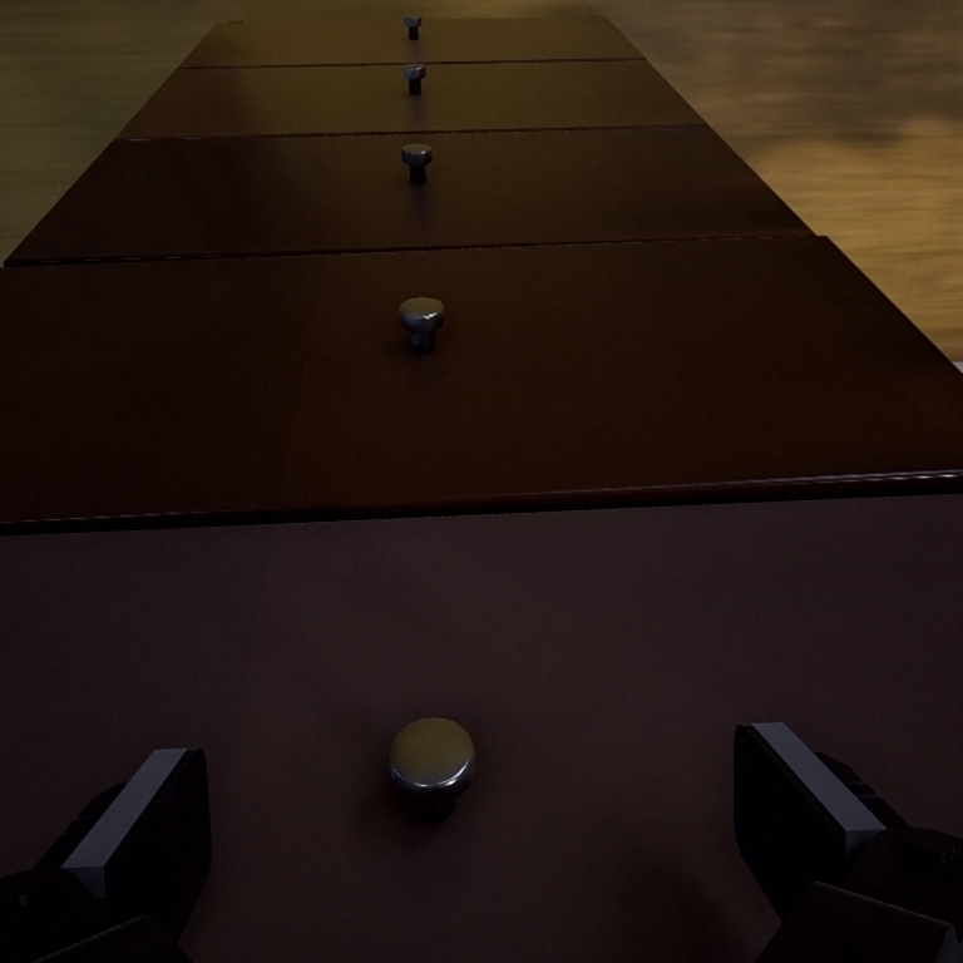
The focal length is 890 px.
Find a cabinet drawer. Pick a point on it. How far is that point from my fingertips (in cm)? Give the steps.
Where the fingertips would meet: pixel (473, 776), depth ~ 14.9 cm
Cabinet drawer: pixel (462, 49), depth ~ 69.8 cm
Forward = object depth - fingertip depth = 69.8 - 14.9 = 54.9 cm
Right of the fingertips ~ -1.4 cm
Down from the fingertips ~ -38.9 cm
Distance = sqrt(forward**2 + right**2 + down**2) = sqrt(54.9**2 + (-1.4)**2 + (-38.9)**2) = 67.3 cm
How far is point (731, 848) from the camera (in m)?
0.162
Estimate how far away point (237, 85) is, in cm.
61.0
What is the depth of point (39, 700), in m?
0.189
